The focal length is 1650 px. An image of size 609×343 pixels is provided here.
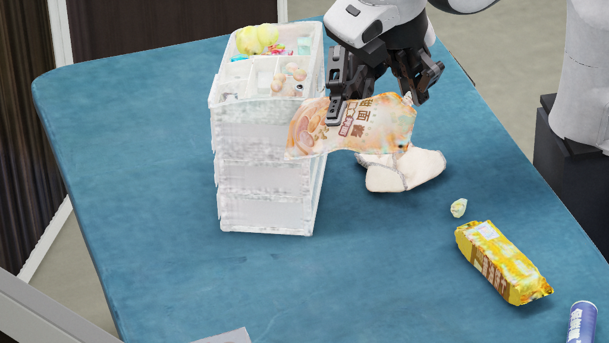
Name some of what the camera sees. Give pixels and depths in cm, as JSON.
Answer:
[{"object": "orange spouted pouch", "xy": [395, 121], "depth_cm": 214.3}, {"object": "cream cloth", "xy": [395, 178], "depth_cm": 250.0}, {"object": "yellow round toy", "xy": [267, 34], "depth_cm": 245.0}, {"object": "yellow biscuit packet", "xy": [487, 243], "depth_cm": 237.4}]

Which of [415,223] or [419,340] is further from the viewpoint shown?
[415,223]

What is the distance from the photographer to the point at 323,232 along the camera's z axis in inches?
97.29

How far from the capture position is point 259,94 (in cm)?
240.8

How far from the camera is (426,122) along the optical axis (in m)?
2.692

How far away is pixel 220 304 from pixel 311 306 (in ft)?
0.424

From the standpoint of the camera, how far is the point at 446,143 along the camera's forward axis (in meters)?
2.646

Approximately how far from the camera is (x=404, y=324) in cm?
230.4

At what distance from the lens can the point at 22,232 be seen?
345.1cm

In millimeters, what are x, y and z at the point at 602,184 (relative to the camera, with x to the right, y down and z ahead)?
(479, 21, 2663)

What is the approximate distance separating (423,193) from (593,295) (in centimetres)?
33.2

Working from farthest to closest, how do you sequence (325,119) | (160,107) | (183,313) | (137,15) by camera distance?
(137,15) → (160,107) → (183,313) → (325,119)

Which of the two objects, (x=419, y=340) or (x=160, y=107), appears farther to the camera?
(x=160, y=107)

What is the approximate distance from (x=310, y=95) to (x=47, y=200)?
4.452 ft

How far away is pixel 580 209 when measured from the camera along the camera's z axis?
2.686 metres

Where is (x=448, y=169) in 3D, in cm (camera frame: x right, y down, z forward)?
(22.6, -0.3, 259.0)

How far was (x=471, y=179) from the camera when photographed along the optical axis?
8.425 ft

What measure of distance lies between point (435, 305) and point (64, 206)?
59.52 inches
